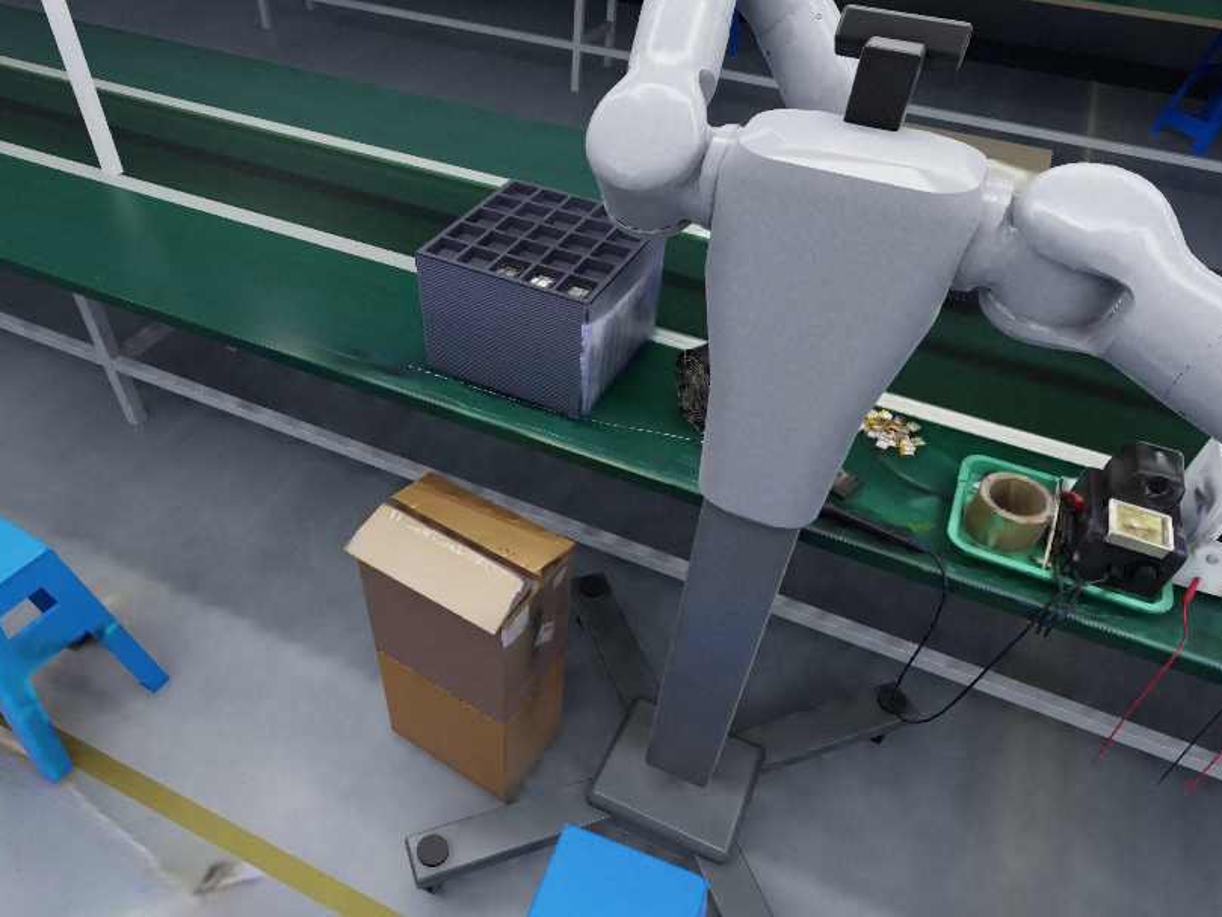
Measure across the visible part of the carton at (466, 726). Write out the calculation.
Actual span ~ 35.5 cm
Edges: (391, 726), (560, 727)
Span in the image = sqrt((560 - 391)**2 + (727 - 726)**2) = 169 px
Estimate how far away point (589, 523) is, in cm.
222.8
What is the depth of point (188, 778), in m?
1.704
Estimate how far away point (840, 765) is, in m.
1.763
